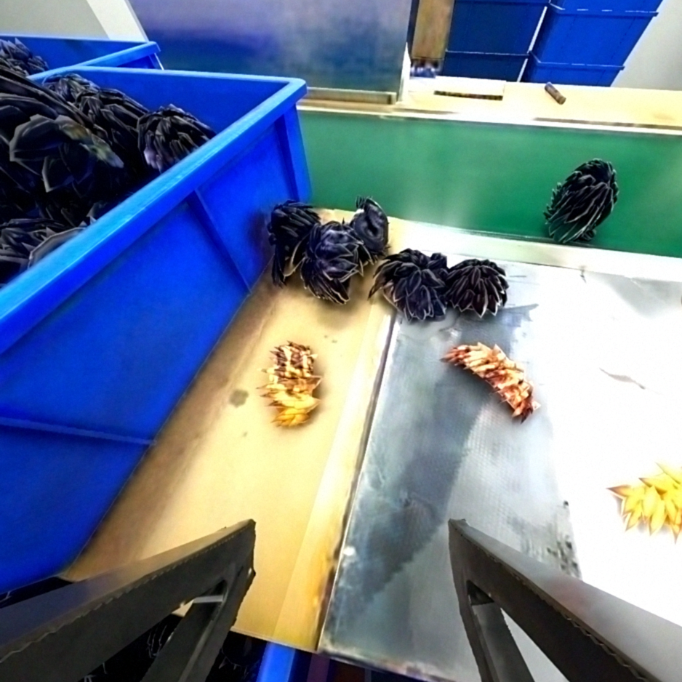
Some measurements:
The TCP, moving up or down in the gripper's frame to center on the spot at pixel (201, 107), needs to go 34.1 cm up.
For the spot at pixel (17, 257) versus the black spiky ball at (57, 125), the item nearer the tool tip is the spot at pixel (17, 257).
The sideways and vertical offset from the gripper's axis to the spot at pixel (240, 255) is 10.7 cm left and 15.1 cm up.
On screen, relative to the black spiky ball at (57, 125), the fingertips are lower.
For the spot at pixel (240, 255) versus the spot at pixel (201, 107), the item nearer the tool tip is the spot at pixel (240, 255).
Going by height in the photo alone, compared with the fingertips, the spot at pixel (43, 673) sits lower.
